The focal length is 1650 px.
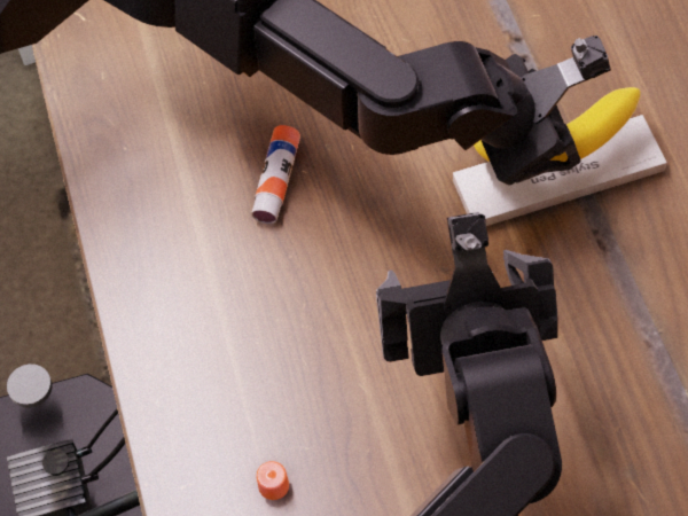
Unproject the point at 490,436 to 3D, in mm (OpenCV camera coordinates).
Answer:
(105, 128, 1187)

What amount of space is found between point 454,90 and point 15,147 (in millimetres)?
1458

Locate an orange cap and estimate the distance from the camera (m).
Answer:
(276, 474), 1.412 m

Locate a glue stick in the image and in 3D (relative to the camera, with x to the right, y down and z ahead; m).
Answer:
(287, 145), at (-0.054, -0.108, 1.574)

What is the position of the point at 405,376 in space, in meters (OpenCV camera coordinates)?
(0.055, 0.106, 1.477)

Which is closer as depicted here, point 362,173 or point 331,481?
point 331,481

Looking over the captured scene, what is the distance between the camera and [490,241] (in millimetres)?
1540

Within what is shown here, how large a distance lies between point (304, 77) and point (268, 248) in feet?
0.725

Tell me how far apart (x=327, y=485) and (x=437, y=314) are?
23.3 centimetres

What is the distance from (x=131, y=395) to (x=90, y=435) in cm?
69.2

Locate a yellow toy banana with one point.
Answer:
(626,101)

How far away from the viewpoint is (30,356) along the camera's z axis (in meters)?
2.483

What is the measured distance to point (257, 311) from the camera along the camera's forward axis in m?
1.517

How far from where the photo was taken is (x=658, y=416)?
4.742ft

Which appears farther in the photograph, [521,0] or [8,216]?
[8,216]

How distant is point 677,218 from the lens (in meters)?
1.542

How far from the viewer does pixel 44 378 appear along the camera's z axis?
210.4 centimetres

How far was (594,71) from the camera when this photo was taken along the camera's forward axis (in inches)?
55.32

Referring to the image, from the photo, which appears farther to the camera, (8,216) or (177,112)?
(8,216)

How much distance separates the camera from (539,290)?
1.309m
